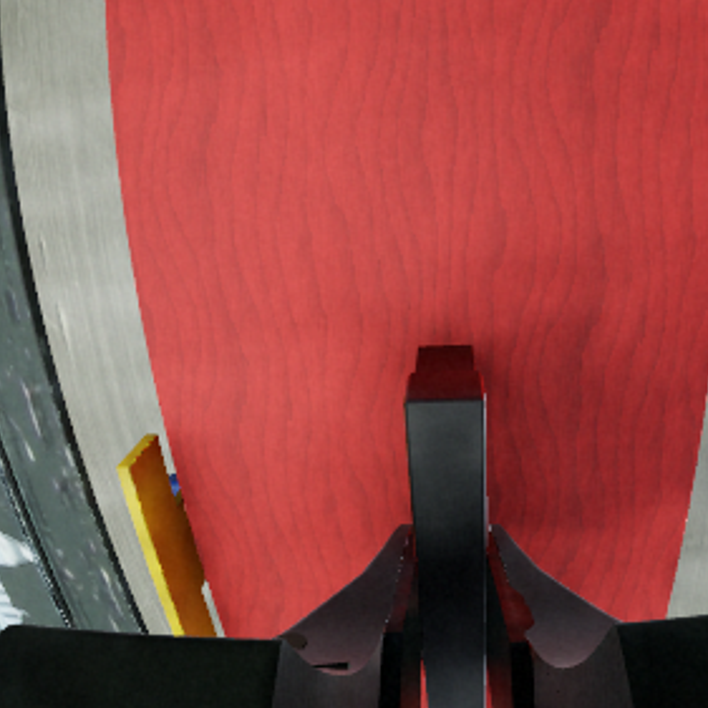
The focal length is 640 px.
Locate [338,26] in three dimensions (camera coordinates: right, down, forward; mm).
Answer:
(-5, -66, 118)

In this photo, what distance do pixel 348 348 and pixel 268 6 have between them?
76 millimetres

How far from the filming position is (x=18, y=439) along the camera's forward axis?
1.145 feet

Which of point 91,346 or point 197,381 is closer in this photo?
point 197,381

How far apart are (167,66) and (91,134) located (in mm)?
194

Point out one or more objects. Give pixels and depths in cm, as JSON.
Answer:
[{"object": "red case", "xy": [154, 495], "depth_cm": 15.0}]

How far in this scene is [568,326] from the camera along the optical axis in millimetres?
132

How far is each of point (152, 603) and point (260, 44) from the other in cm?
35.7

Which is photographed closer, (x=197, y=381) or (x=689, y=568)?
(x=197, y=381)

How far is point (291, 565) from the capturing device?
0.536 ft

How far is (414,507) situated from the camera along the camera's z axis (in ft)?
0.371

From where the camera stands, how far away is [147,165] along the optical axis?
0.132 m

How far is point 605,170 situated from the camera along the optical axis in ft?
0.392

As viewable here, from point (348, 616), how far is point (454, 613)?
1.68 inches

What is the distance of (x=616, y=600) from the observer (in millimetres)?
155

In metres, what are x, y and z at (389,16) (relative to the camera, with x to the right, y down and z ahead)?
(0.005, -0.068, 0.116)

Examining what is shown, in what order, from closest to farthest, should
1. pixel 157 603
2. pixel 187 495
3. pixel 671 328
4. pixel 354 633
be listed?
pixel 354 633 < pixel 671 328 < pixel 187 495 < pixel 157 603

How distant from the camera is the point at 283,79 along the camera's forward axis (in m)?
0.123
